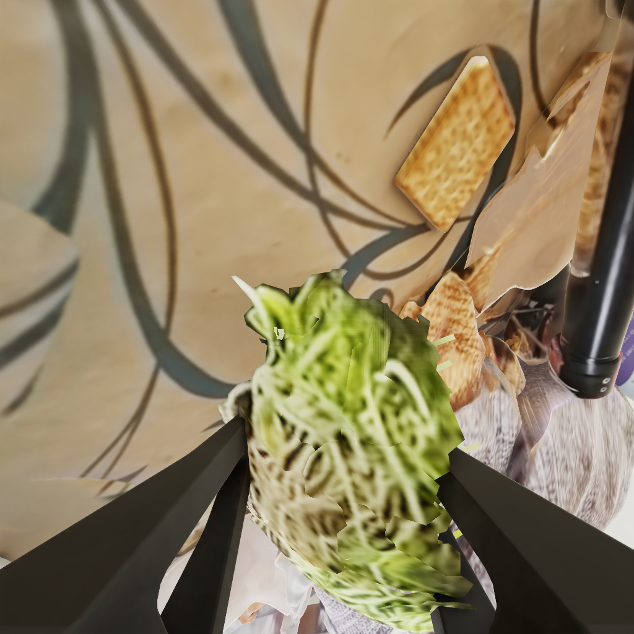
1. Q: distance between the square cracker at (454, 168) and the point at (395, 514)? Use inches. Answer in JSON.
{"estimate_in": 6.4}
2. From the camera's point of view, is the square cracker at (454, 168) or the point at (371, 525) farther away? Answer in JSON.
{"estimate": "square cracker at (454, 168)"}
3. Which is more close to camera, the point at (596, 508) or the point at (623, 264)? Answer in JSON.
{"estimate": "point at (623, 264)"}
